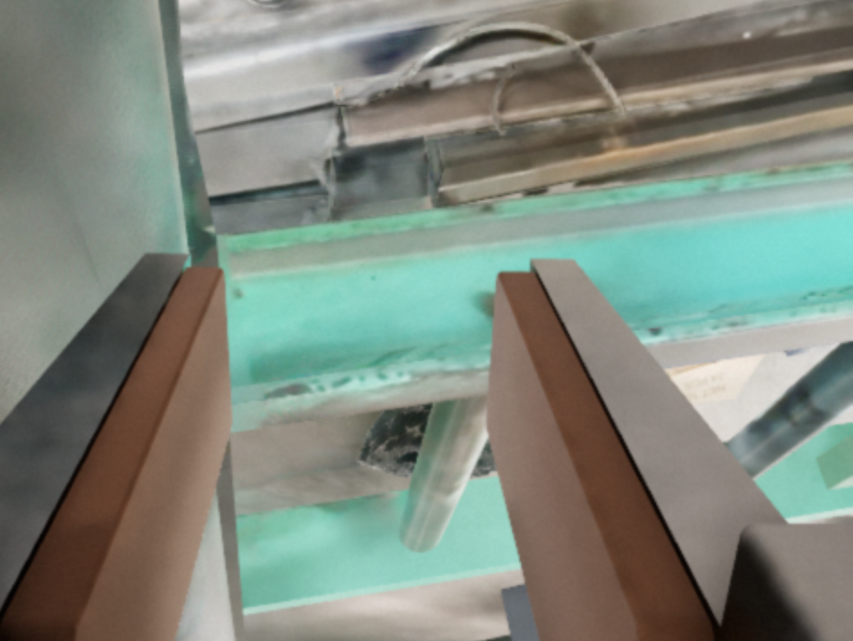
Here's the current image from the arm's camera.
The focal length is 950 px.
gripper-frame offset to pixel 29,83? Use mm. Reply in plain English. Roughly 33 mm left, 19 mm up and 23 mm forward.
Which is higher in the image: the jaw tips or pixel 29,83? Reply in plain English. Pixel 29,83 is higher in the image.
